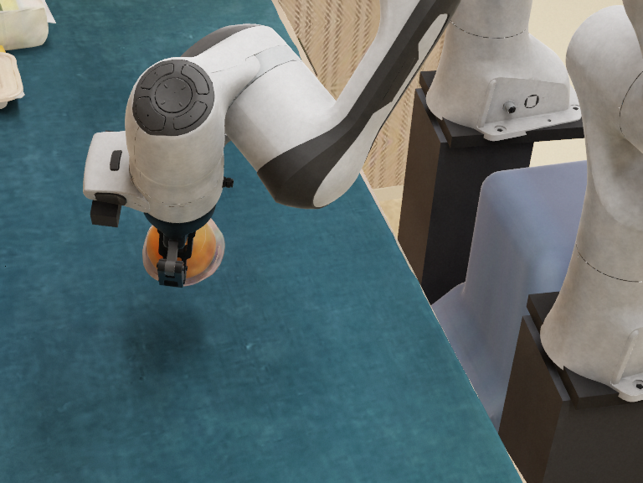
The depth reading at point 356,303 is 152 cm.
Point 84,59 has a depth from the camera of 191 cm.
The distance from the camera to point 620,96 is 124 cm.
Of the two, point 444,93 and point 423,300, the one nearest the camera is point 423,300.
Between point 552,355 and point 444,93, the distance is 50 cm.
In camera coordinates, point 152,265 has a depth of 139 cm.
